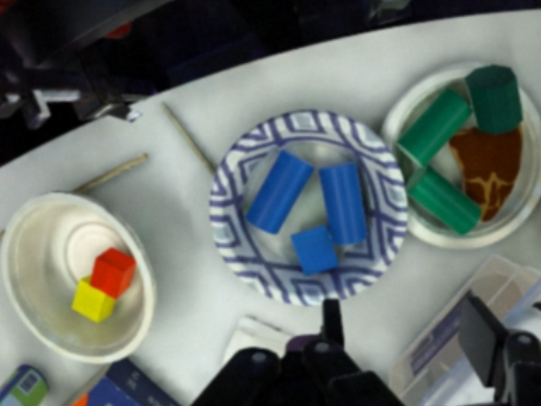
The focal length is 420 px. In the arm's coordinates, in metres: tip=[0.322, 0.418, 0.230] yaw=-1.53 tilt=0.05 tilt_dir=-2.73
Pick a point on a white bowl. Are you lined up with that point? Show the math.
White bowl: pixel (58, 243)
Going straight down, the gripper lands at: (360, 217)
Error right in the picture ≈ -0.278 m
Error up in the picture ≈ -0.026 m
Picture right, in the arm's axes = (cos(yaw), sin(yaw)) = (cos(-1.53), sin(-1.53)) = (0.041, -0.999)
Picture up, in the arm's axes = (-sin(yaw), cos(yaw)) = (0.999, 0.041)
Move = error right × picture right + error up × picture up = -0.278 × (0.041, -0.999) + (-0.026) × (0.999, 0.041) = (-0.037, 0.277) m
New position = tip + move = (0.322, 0.418) + (-0.037, 0.277) = (0.285, 0.695) m
Length of the move = √((-0.037)² + 0.277²) = 0.279 m
Lined up (within 0.02 m)? 0.279 ≥ 0.02, so no
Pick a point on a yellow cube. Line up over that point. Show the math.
Yellow cube: pixel (93, 297)
Going straight down, the gripper lands at: (360, 217)
Error right in the picture ≈ -0.231 m
Error up in the picture ≈ -0.067 m
Picture right, in the arm's axes = (cos(yaw), sin(yaw)) = (cos(-1.53), sin(-1.53)) = (0.041, -0.999)
Picture up, in the arm's axes = (-sin(yaw), cos(yaw)) = (0.999, 0.041)
Move = error right × picture right + error up × picture up = -0.231 × (0.041, -0.999) + (-0.067) × (0.999, 0.041) = (-0.076, 0.228) m
New position = tip + move = (0.322, 0.418) + (-0.076, 0.228) = (0.246, 0.646) m
Length of the move = √((-0.076)² + 0.228²) = 0.240 m
Lined up to begin with (within 0.02 m)? 0.240 ≥ 0.02, so no
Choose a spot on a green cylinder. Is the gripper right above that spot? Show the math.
Green cylinder: pixel (450, 113)
Going straight down, the gripper lands at: (360, 217)
Error right in the picture ≈ 0.065 m
Error up in the picture ≈ 0.081 m
Picture right, in the arm's axes = (cos(yaw), sin(yaw)) = (cos(-1.53), sin(-1.53)) = (0.041, -0.999)
Picture up, in the arm's axes = (-sin(yaw), cos(yaw)) = (0.999, 0.041)
Move = error right × picture right + error up × picture up = 0.065 × (0.041, -0.999) + 0.081 × (0.999, 0.041) = (0.084, -0.062) m
New position = tip + move = (0.322, 0.418) + (0.084, -0.062) = (0.406, 0.356) m
Length of the move = √(0.084² + (-0.062)²) = 0.104 m
Lined up (within 0.02 m)? 0.104 ≥ 0.02, so no
